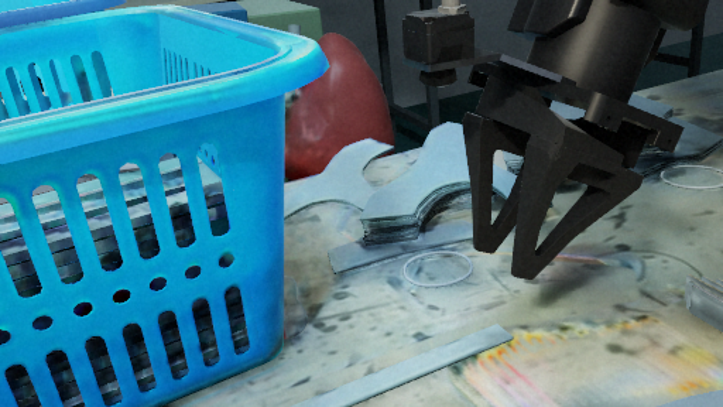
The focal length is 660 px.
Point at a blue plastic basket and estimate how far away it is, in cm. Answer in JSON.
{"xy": [44, 143], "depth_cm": 24.6}
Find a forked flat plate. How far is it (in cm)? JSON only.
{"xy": [341, 183], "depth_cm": 62.2}
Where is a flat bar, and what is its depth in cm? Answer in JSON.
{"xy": [486, 338], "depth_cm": 38.3}
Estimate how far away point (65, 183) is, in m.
0.277
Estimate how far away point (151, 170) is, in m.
0.294
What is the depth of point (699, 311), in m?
0.375
